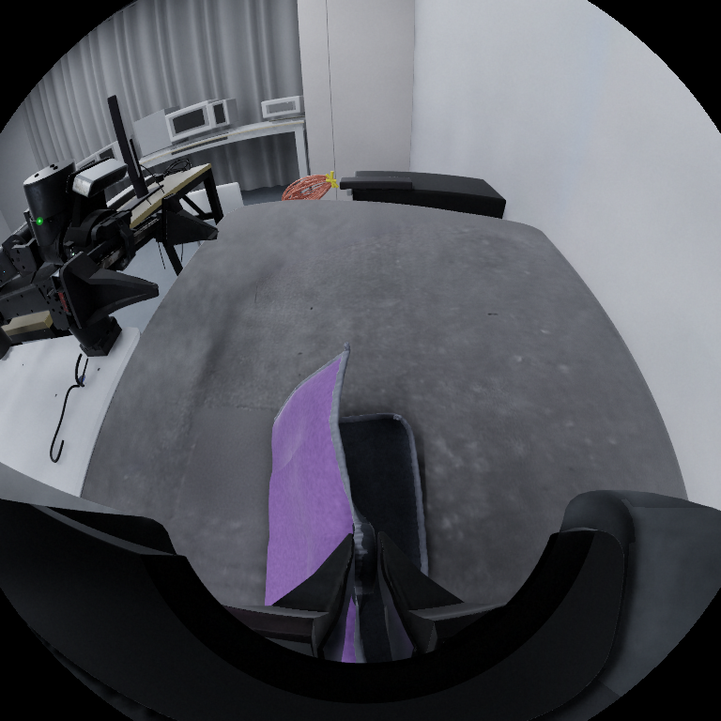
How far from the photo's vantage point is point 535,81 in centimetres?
36.1

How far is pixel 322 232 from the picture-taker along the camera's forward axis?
19.25 inches

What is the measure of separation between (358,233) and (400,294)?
18.4 cm

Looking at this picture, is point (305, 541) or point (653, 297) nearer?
point (305, 541)

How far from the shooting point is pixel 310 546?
15.0 cm

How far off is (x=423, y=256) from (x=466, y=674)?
469 millimetres

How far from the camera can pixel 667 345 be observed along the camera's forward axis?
232 millimetres

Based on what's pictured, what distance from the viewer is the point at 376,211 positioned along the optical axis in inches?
21.41

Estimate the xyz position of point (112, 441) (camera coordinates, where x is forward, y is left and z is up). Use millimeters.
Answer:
(241, 283, -93)

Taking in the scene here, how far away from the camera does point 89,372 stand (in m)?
0.298

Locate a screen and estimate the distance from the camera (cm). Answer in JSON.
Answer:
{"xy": [131, 168], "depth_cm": 61.5}

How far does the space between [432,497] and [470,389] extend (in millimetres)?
117

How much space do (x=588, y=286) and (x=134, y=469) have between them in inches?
27.71

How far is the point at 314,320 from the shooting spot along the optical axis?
13.62 inches

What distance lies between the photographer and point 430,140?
1.347 metres

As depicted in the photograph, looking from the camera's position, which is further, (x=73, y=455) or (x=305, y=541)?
(x=73, y=455)

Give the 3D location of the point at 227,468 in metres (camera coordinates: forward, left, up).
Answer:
(0.233, 0.119, -0.098)

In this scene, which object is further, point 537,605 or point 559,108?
point 559,108
